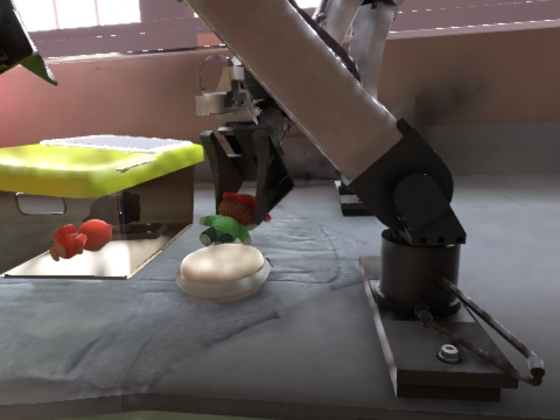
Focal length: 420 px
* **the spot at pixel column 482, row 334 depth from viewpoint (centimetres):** 32.1
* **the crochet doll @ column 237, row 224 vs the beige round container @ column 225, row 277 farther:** crochet doll
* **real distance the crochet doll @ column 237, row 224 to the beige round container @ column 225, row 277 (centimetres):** 14.0
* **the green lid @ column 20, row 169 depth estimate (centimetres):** 39.6
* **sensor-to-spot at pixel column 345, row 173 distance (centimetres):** 32.0
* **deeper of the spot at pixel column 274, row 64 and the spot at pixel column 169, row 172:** spot at pixel column 169, row 172
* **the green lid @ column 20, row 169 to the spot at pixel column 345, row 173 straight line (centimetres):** 31.4
